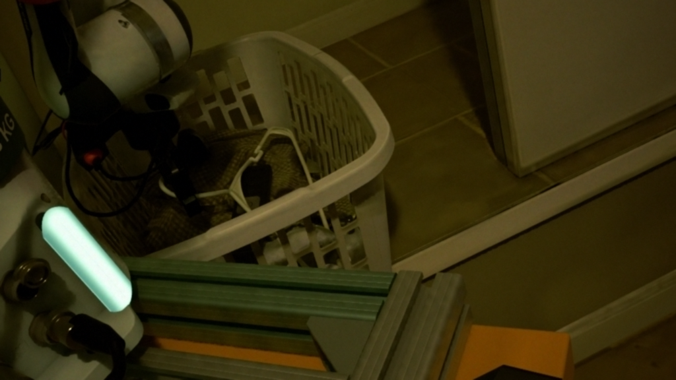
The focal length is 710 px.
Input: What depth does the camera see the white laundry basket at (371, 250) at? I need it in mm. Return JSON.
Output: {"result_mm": 910}
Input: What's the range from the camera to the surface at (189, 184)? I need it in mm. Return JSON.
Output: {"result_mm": 957}
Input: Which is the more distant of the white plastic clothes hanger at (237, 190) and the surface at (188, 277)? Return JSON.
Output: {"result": "white plastic clothes hanger at (237, 190)"}
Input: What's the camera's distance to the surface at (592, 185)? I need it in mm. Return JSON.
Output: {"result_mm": 1108}
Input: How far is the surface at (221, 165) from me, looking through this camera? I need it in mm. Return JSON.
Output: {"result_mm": 1214}
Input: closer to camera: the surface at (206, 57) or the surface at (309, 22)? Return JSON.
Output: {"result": "surface at (206, 57)"}
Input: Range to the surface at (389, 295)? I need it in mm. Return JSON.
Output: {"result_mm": 386}
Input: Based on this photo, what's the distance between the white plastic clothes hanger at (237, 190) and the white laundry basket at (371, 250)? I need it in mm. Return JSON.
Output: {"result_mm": 260}
